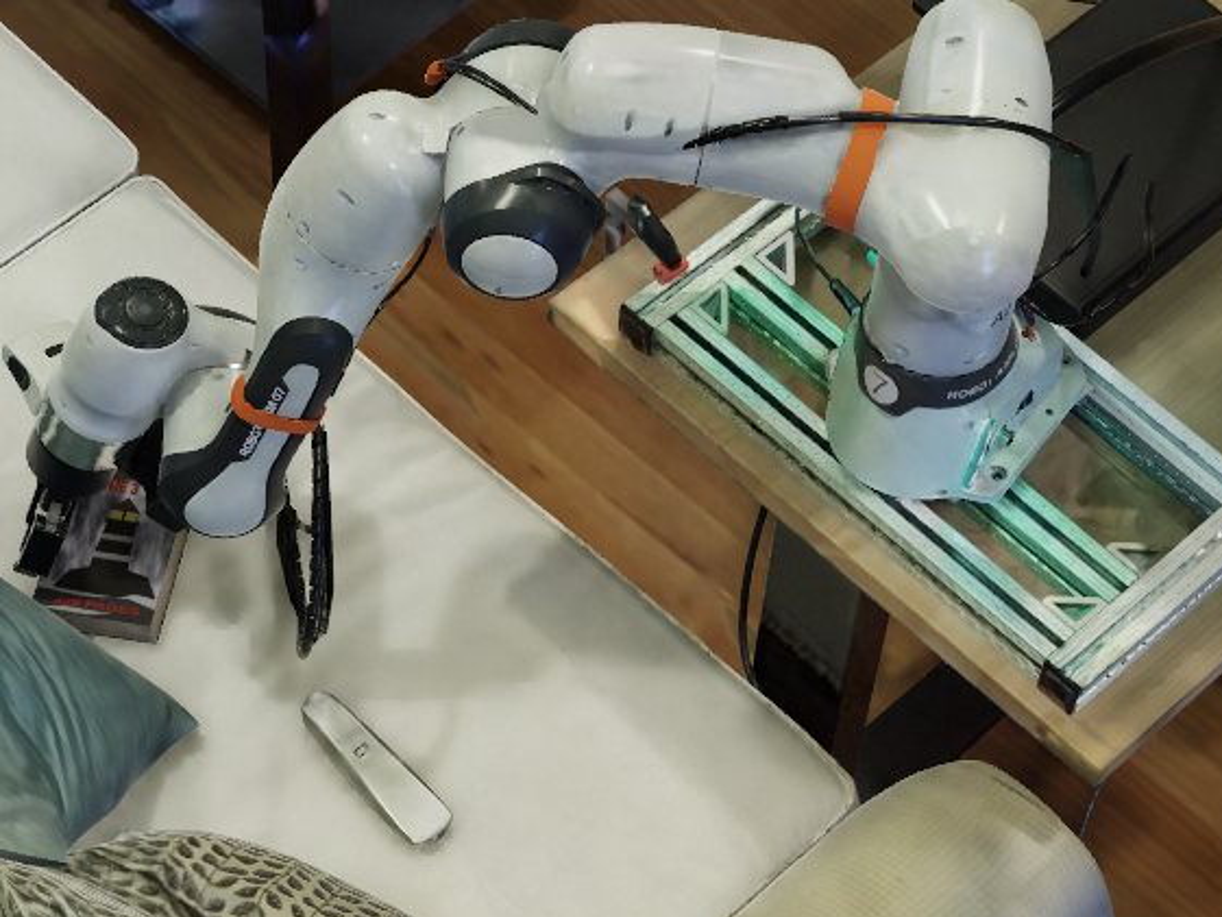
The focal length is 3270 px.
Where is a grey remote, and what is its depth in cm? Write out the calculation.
Pixel: (390, 785)
Edges: (307, 698), (439, 840)
Size in pixels = sqrt((439 - 307)^2 + (840 - 698)^2) = 194 px
True size ≈ 17.0 cm
Depth = focal length * true size / size in pixels = 3270 * 17.0 / 194 = 286.5 cm
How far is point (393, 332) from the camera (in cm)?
358.5
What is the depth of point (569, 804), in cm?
275.8
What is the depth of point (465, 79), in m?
2.371
